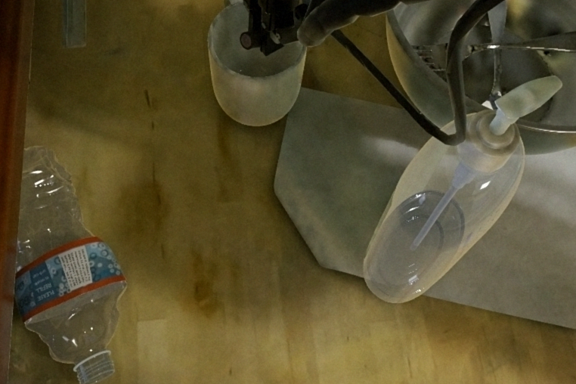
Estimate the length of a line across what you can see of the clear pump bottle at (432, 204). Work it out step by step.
Actual size ≈ 6.1 cm
Edge pixels: (399, 180), (479, 239)
Apparent size = √((479 − 399)² + (239 − 180)²) = 99 px
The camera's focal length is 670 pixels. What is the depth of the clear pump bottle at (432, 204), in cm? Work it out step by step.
Depth = focal length × actual size / apparent size = 670 × 6.1 / 99 = 41.3 cm
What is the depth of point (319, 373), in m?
0.532
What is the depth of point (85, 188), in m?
0.597
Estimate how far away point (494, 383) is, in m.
0.534
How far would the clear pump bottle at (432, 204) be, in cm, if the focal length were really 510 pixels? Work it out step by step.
Depth = focal length × actual size / apparent size = 510 × 6.1 / 99 = 31.4 cm
